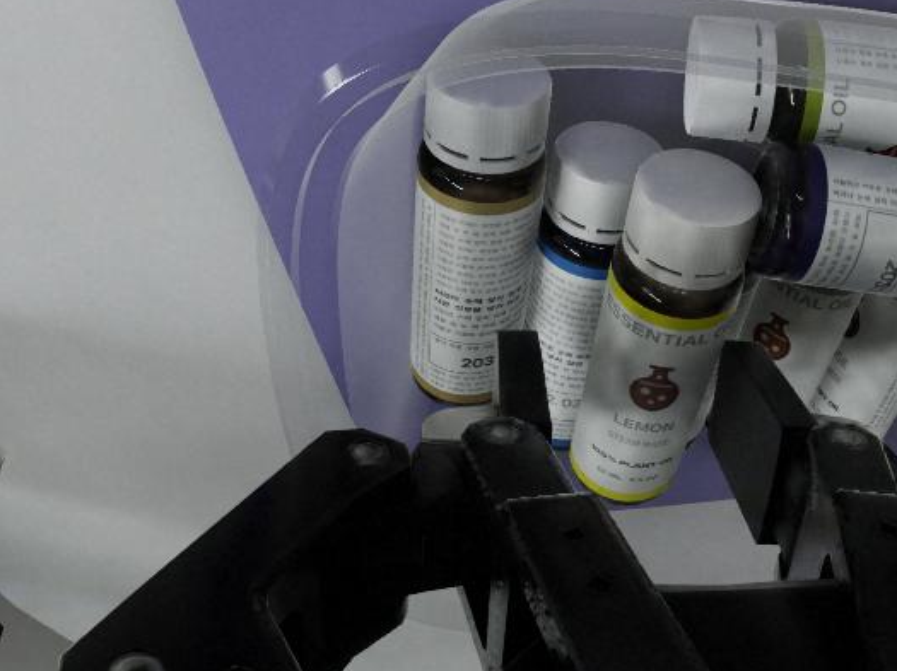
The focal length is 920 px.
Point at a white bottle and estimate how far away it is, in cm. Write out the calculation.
Position in the image: (653, 393)
Edge pixels: (589, 363), (705, 392)
Apparent size = √((705 - 589)² + (392 - 363)²) = 120 px
Real size ≈ 2.3 cm
Distance = focal length · real size / apparent size = 920 · 2.3 / 120 = 17.6 cm
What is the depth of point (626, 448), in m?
0.175
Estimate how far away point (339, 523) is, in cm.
10.6
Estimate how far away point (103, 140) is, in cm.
19.3
